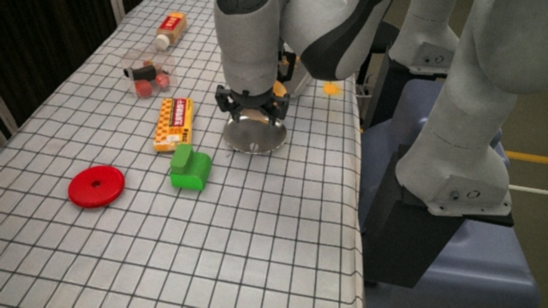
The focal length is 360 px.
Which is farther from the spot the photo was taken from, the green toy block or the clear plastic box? clear plastic box
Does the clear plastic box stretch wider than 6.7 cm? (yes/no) Yes
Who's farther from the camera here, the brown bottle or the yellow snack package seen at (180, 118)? brown bottle
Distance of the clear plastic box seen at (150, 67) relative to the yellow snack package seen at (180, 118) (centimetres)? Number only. 15.3
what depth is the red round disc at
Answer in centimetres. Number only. 65.3
